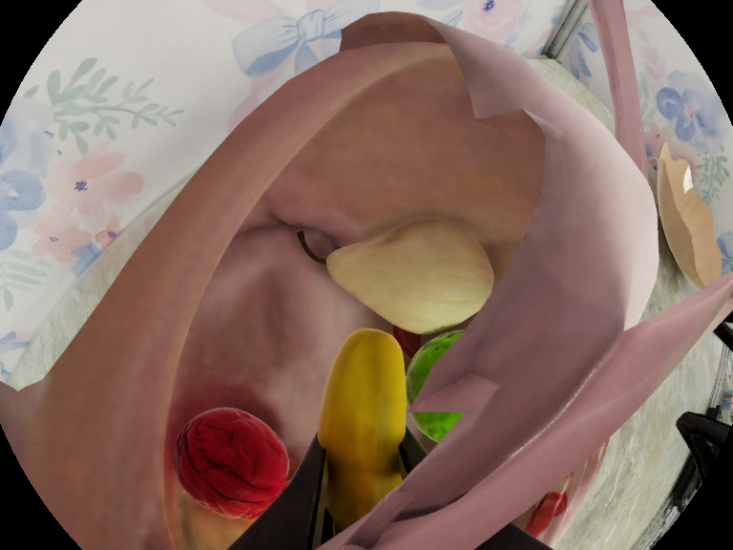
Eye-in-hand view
The camera sees the beige scalloped plate at pixel [664, 201] at a depth of 7.4 inches.
A string stretched from the red wrinkled ball at pixel [214, 451] to the pale yellow fake pear at pixel [430, 252] would measure 5.4 inches.
Taking depth into account, the spot at pixel [265, 297] and the beige scalloped plate at pixel [664, 201] are 18.2 inches apart.
The real-world distance between the spot at pixel [398, 383] and the spot at pixel [292, 355] is approximately 4.0 inches.
Measured from the camera, the spot at pixel [327, 387] is 3.1 inches away.
Seen from the camera, the pale yellow fake pear at pixel [430, 252] lies at a depth of 4.8 inches.
